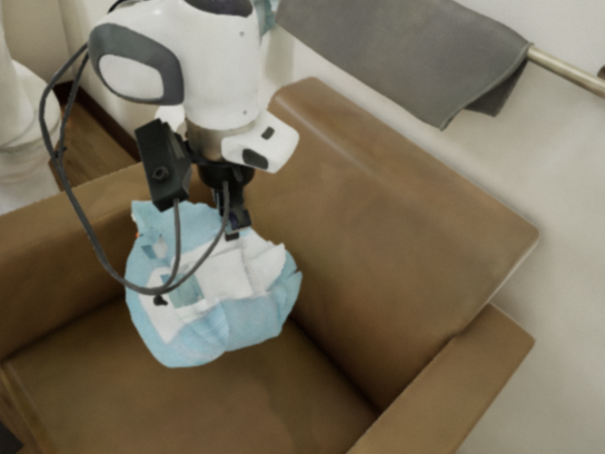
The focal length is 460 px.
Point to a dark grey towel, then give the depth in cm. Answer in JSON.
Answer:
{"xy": [459, 43], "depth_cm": 64.1}

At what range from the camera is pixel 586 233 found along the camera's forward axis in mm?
730

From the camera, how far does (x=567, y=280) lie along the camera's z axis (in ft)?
2.591

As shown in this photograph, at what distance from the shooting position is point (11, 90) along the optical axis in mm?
1205

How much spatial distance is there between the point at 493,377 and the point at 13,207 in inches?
61.11

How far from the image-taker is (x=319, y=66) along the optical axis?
968 millimetres

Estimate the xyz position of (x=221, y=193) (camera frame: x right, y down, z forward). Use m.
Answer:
(-0.106, -0.045, 0.598)

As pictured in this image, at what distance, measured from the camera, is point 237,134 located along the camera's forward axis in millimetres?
500

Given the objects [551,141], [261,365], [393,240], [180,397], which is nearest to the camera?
[551,141]

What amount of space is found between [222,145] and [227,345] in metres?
0.283

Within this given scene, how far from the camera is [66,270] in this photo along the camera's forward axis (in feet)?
2.725

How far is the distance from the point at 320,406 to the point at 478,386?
1.043ft

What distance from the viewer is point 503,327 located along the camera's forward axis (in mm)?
809

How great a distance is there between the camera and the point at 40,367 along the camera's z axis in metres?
0.860

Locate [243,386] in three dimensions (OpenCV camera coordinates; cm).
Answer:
(-11.6, 30.9, 89.4)

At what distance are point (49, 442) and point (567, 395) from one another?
953mm

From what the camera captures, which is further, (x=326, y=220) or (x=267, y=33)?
(x=267, y=33)
